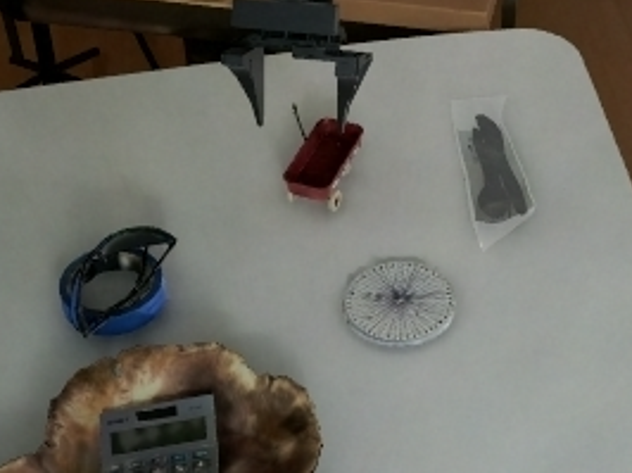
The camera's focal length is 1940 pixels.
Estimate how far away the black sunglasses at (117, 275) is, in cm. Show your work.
True size ≈ 5.6 cm
Edges: (92, 250), (136, 294)
Size in the image = sqrt((136 - 92)^2 + (294 - 250)^2) = 62 px
Depth = focal length * true size / size in the image = 1940 * 5.6 / 62 = 175.2 cm
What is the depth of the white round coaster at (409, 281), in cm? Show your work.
True size ≈ 10.4 cm
Edges: (342, 304), (456, 304)
Size in the image = 456 - 342 = 114 px
Depth = focal length * true size / size in the image = 1940 * 10.4 / 114 = 177.0 cm
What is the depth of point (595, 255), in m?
1.82
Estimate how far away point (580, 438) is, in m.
1.65
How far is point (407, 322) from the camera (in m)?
1.75
